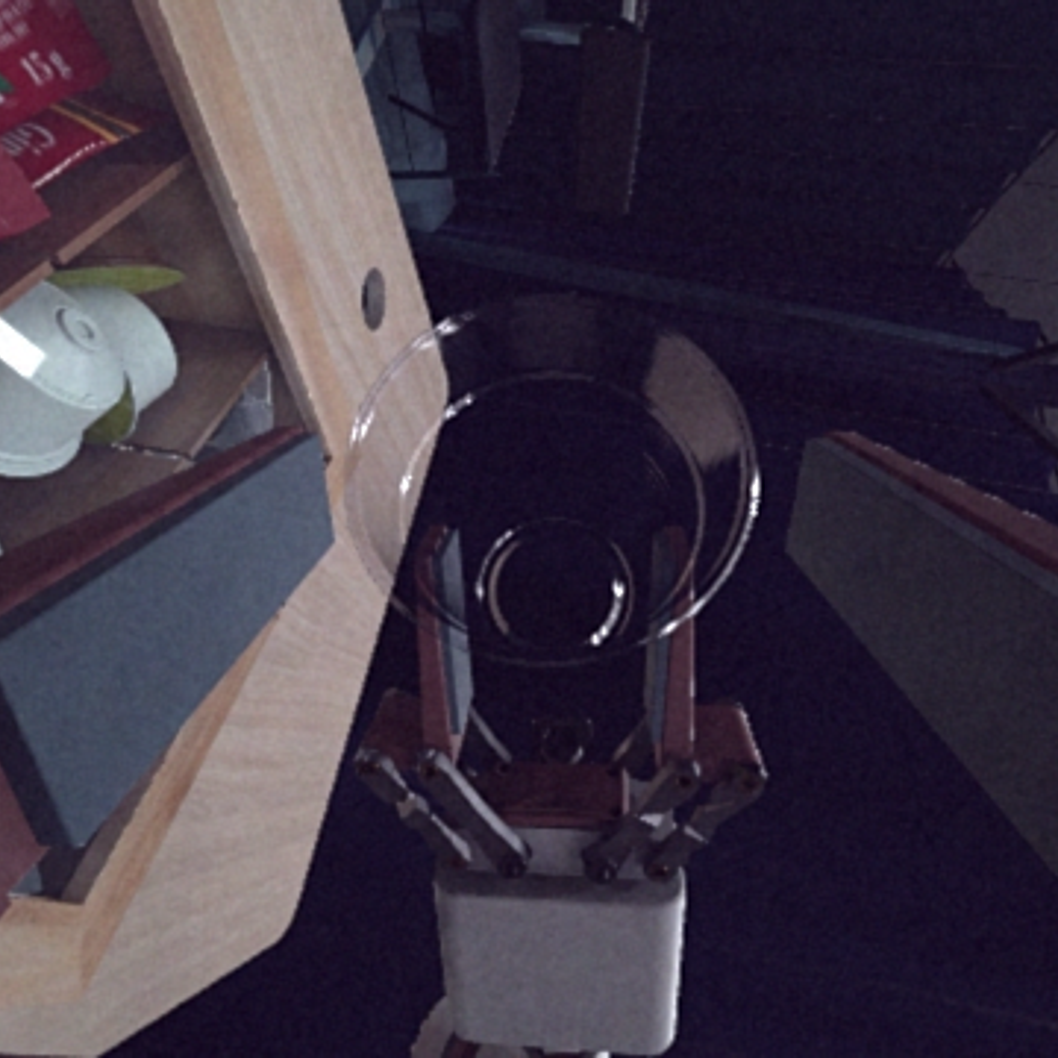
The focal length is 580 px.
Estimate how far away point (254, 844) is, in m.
0.442
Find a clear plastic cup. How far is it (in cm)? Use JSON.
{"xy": [515, 442], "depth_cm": 14.8}
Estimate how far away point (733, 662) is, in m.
1.466
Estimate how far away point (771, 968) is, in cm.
122.0
